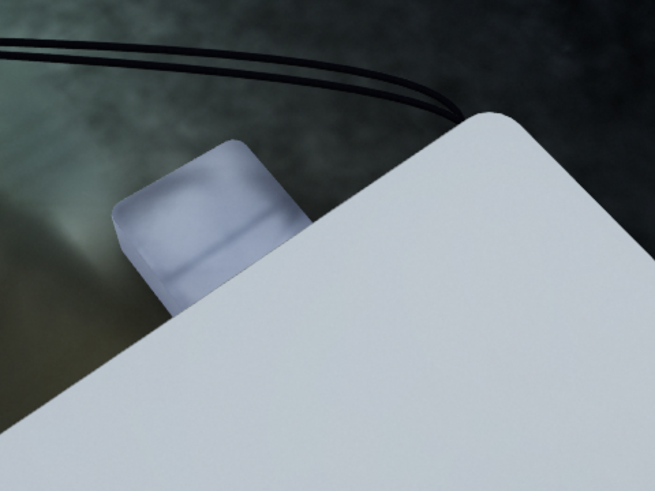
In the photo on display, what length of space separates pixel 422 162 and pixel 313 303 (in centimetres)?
6.9

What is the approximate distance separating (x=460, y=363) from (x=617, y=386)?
53mm

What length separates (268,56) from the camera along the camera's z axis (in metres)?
0.77

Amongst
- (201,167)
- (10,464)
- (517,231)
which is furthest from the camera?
(201,167)

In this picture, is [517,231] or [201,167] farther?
[201,167]

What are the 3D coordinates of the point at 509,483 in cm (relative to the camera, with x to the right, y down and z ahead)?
(5.7, 7.5, 31.7)

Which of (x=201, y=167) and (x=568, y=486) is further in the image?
(x=201, y=167)

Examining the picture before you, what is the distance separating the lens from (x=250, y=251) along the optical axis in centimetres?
77.9

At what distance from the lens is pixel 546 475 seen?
12.55 inches

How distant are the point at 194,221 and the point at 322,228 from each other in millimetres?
446

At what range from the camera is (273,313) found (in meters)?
0.34

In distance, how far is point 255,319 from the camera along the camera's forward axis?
1.104 ft

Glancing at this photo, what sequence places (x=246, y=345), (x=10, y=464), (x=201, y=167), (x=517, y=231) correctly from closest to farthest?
(x=10, y=464), (x=246, y=345), (x=517, y=231), (x=201, y=167)

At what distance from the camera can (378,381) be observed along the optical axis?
1.081 ft

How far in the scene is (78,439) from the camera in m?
0.32

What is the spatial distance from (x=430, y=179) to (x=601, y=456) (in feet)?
0.37

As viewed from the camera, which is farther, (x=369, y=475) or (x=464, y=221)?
(x=464, y=221)

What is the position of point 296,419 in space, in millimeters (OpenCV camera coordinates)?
(-10, 55, 322)

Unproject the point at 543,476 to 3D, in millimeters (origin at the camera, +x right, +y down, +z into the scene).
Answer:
(69, 73, 318)

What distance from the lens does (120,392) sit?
1.061 feet

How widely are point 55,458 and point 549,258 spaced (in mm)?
177

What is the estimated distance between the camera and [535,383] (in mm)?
332

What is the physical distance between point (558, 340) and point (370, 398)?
0.223ft
